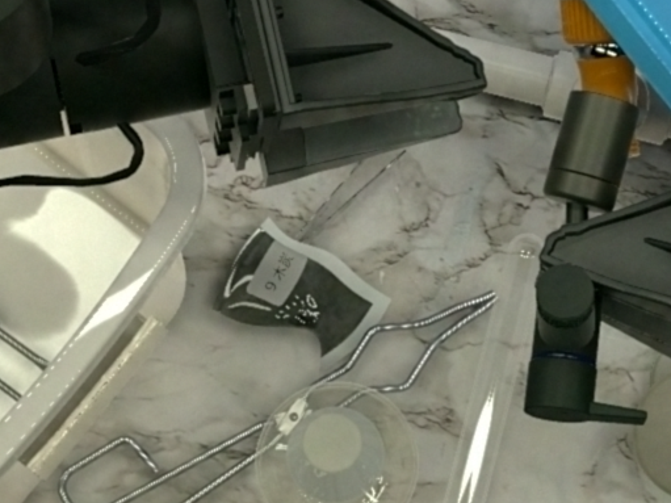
**Question:** the black faucet at (x=558, y=318) vs point (x=298, y=269), which is further away
Use a full sentence.
**Answer:** Given the black faucet at (x=558, y=318) and point (x=298, y=269), the farther one from the lens is point (x=298, y=269).

**Question:** Next: point (x=603, y=250) or the small dark packet at (x=250, y=292), which is closer to the camera? Use a full sentence.
**Answer:** Checking point (x=603, y=250) against the small dark packet at (x=250, y=292), the one with less depth is point (x=603, y=250).

**Question:** How far does the camera sit from point (x=642, y=378)? In cm, please. Tell me briefly.
**Answer:** The depth at point (x=642, y=378) is 105.2 centimeters.

